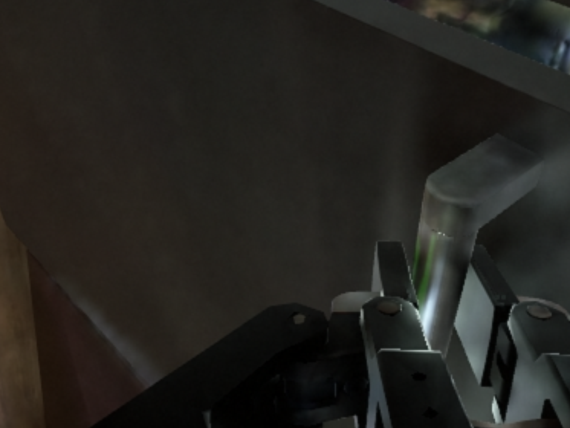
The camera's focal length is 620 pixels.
> Estimate how far from the lens the spot at (3,138) is. I need it in metres. Roughly is fine.
0.56
> How much is the distance from the spot at (378,304) to the spot at (95,138)? I need it in metres. Roughly is fine.
0.30
> Which is further into the scene, the spot at (459,136) or the spot at (95,138)?
spot at (95,138)
